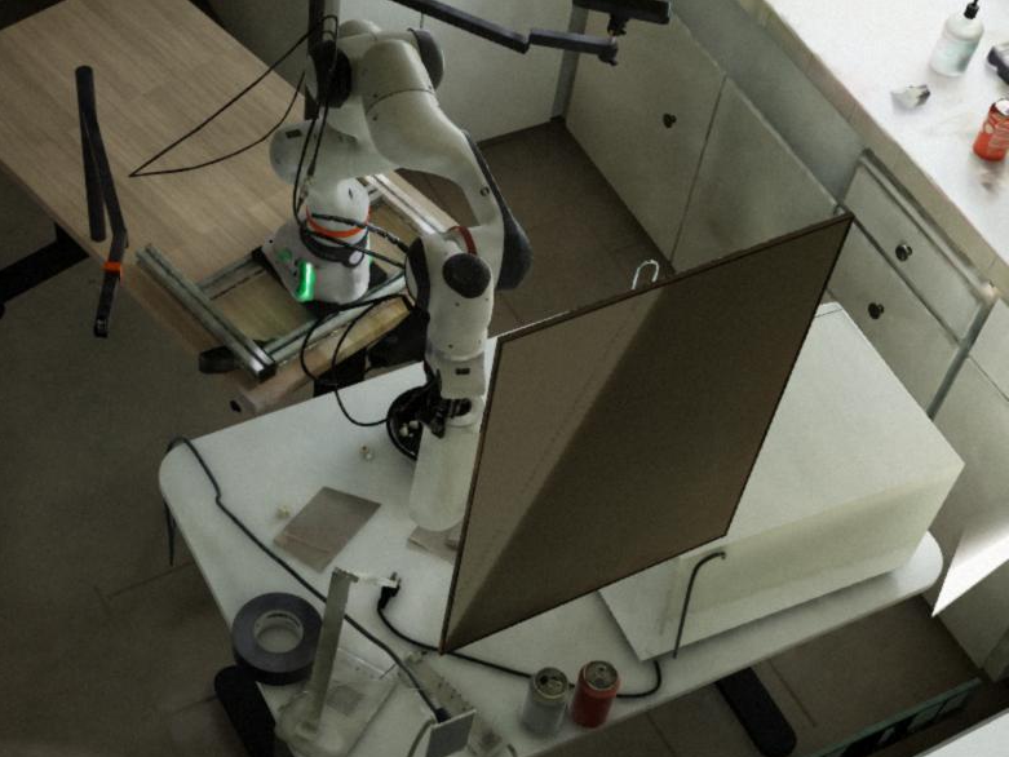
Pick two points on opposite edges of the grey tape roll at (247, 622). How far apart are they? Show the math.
True span ~ 15.8 cm
Edge pixels: (265, 684), (283, 592)
Apparent span = sqrt((283 - 265)**2 + (684 - 592)**2) = 94 px
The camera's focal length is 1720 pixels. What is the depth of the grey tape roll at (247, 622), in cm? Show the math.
Depth = focal length * true span / apparent span = 1720 * 15.8 / 94 = 289.1 cm
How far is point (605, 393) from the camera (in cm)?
196.0
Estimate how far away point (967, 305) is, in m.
3.36
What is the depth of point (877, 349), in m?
3.67
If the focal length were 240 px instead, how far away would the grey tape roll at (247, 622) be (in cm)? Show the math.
Depth = focal length * true span / apparent span = 240 * 15.8 / 94 = 40.3 cm
